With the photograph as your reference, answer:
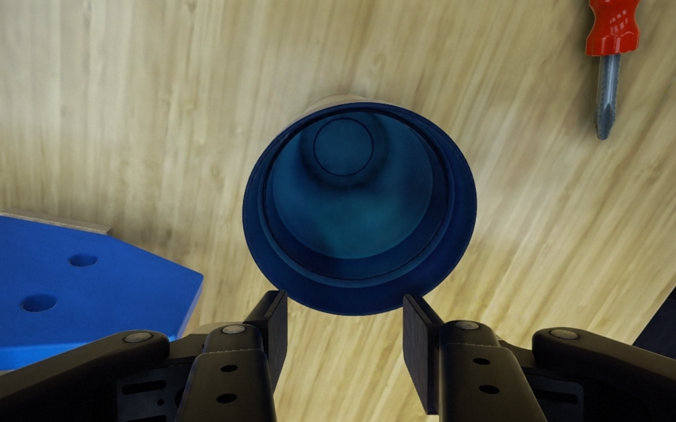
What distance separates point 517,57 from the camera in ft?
0.776

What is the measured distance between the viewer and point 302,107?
24.3 centimetres

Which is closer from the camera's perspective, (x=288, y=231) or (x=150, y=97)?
(x=288, y=231)

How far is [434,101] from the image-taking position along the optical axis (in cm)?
24.5

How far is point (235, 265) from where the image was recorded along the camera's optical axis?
0.940 ft

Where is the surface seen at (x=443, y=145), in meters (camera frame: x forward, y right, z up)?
(0.142, 0.038, 0.024)

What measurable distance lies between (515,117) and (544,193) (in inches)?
2.40

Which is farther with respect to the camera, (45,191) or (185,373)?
(45,191)

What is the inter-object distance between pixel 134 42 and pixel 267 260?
0.527ft

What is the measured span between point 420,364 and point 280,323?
0.139 ft

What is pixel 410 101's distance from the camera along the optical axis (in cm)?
24.4

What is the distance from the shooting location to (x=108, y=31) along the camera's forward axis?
221 millimetres

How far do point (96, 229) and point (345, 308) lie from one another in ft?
0.633

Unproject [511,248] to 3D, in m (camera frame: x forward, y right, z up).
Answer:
(0.292, 0.129, -0.028)

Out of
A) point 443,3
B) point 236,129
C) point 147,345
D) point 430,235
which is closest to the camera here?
point 147,345

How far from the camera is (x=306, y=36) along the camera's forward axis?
8.91 inches

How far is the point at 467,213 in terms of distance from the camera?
147 millimetres

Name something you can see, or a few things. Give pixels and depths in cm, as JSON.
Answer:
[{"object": "small dark blue cup", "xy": [370, 171], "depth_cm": 24.1}, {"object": "red screwdriver", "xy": [616, 37], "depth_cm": 21.2}]
